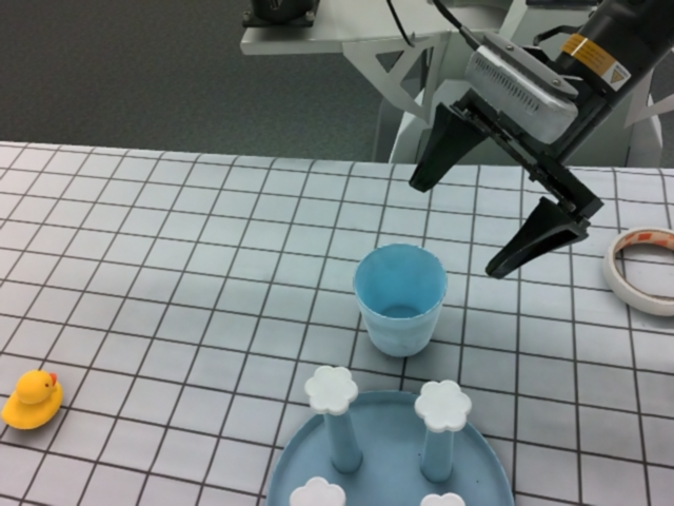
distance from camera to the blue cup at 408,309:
53.1 centimetres
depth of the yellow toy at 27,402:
47.8 centimetres
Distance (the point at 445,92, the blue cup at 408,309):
42.4 centimetres
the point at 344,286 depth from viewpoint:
55.8 centimetres
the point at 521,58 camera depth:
35.6 centimetres
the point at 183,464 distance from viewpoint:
46.5 centimetres
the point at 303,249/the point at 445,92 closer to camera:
the point at 303,249
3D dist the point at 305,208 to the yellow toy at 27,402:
32.1 centimetres
